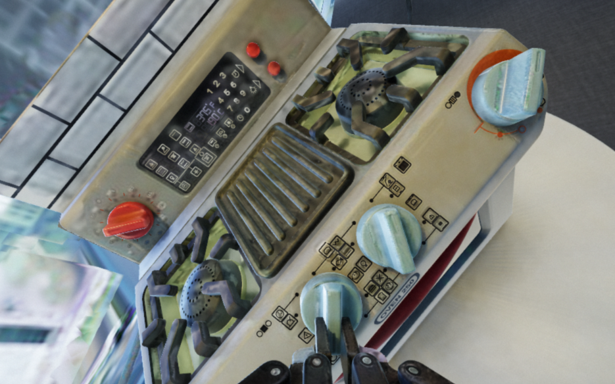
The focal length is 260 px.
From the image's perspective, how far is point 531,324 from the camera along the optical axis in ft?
1.198

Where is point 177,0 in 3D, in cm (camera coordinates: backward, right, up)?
(-24.8, -12.7, 18.8)

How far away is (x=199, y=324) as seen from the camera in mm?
195

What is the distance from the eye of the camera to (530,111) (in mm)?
146

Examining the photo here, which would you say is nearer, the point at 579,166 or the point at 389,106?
the point at 389,106

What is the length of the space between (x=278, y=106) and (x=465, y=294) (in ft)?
1.354

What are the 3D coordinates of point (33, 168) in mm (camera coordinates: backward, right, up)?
(-250, -267, 23)

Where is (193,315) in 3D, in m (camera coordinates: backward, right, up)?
(-0.221, -0.097, -0.105)

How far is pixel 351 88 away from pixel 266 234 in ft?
0.488

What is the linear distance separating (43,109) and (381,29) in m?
0.322

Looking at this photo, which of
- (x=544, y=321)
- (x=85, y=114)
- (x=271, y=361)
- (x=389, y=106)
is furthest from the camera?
(x=544, y=321)

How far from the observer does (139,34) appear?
244mm

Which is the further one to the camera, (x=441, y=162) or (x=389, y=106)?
(x=389, y=106)

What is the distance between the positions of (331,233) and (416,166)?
2.86 inches

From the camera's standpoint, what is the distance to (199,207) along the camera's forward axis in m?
0.282

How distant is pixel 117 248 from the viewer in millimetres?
292

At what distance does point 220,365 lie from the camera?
0.179 metres

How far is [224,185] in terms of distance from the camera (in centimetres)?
26.2

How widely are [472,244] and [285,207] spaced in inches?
12.34

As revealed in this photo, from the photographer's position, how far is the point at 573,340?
0.337 metres

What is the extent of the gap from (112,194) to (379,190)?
27.6 cm

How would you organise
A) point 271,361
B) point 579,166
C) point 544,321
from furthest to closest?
point 579,166 → point 544,321 → point 271,361

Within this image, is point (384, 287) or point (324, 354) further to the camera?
point (384, 287)
